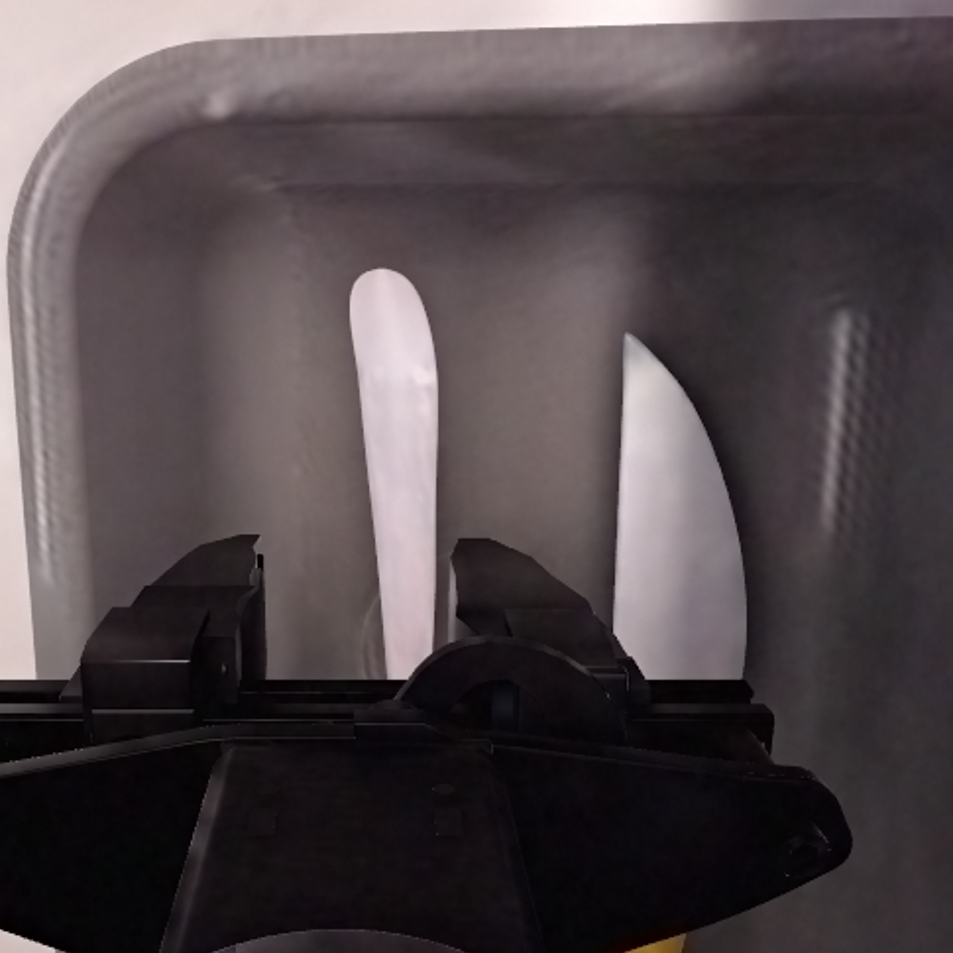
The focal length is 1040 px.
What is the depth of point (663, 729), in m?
0.122
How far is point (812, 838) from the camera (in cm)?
10.3
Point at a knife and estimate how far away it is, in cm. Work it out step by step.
Pixel: (659, 574)
Opposite edges: (618, 505), (730, 505)
Span in the image = 730 - 618 = 112 px
True span ≈ 2.1 cm
Distance = focal length · true span / span in the image = 1040 · 2.1 / 112 = 19.5 cm
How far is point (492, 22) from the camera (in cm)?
15.5
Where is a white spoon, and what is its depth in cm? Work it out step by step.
Pixel: (395, 460)
Opposite edges: (367, 476), (436, 469)
Span in the image = √((436 - 367)² + (476 - 469)²) = 69 px
True span ≈ 1.4 cm
Distance = focal length · true span / span in the image = 1040 · 1.4 / 69 = 21.1 cm
